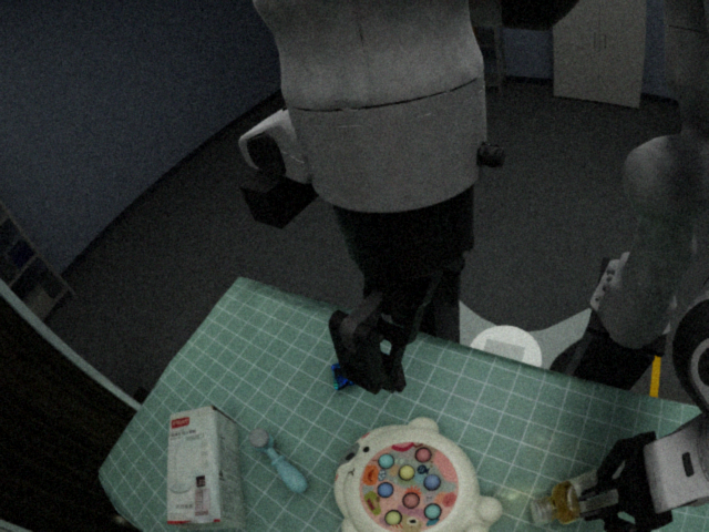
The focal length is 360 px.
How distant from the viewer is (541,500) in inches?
14.81

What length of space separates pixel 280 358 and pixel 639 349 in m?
0.713

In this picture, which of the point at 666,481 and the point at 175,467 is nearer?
the point at 666,481

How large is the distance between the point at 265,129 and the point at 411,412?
0.529 m

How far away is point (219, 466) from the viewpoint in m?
0.486

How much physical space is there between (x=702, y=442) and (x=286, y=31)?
0.392m

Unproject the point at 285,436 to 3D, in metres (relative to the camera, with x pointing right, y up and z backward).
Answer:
(-0.124, -0.304, -0.583)

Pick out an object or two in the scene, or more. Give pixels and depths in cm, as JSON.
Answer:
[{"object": "blue toy mallet", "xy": [289, 473], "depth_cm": 49.8}]

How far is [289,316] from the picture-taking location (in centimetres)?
78.3

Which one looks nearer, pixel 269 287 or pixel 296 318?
pixel 296 318

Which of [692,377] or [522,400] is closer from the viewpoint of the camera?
[692,377]

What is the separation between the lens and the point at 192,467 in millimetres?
484

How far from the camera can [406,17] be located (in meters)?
0.092

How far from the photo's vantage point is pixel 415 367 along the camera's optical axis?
24.56 inches

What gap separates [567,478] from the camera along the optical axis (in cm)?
41.1

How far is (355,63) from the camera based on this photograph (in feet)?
0.338

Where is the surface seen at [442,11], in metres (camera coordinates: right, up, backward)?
(0.029, 0.083, -0.095)

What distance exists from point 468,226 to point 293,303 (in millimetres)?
675
